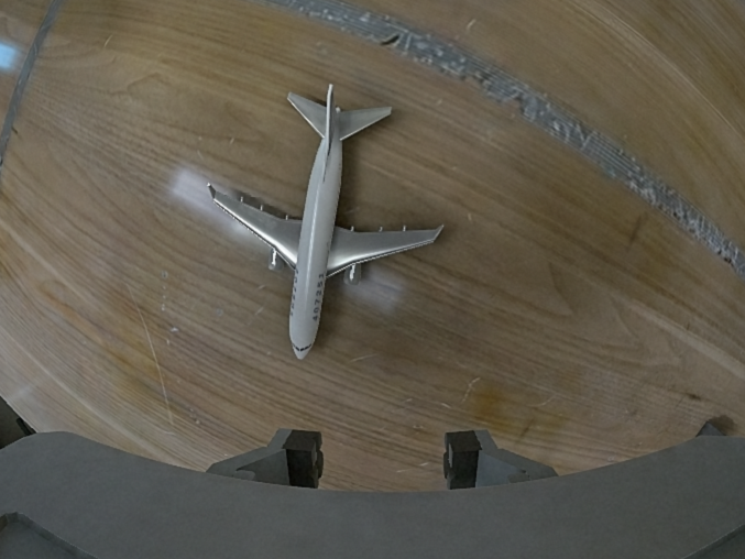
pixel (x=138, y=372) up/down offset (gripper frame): 2.0 cm down.
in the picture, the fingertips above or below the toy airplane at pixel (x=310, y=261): Below.
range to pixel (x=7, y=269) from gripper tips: 36.1 cm.
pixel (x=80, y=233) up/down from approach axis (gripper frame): 8.3 cm up.
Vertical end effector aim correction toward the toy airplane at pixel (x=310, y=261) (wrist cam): Up.
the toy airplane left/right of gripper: Left.
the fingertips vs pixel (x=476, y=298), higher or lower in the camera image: Lower.
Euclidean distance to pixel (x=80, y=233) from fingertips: 25.3 cm.
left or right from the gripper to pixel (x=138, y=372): Left.
